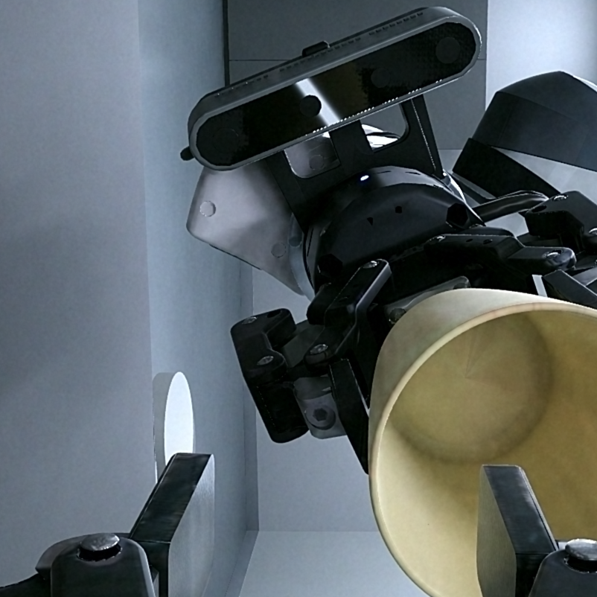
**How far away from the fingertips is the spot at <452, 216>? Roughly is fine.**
The fingertips are 22 centimeters from the spot at <452, 216>.

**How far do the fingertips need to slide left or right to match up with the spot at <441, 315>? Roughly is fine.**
Best guess: 2 centimeters to the right.

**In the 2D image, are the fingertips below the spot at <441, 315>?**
Yes.

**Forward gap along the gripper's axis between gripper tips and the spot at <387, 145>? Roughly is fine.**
Close to 24 centimeters.

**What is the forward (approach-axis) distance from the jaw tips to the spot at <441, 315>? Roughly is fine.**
5 centimeters ahead.

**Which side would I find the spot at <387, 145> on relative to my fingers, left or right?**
Should be right.

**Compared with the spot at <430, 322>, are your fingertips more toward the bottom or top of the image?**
The fingertips are nearer the bottom of the image than the spot at <430, 322>.

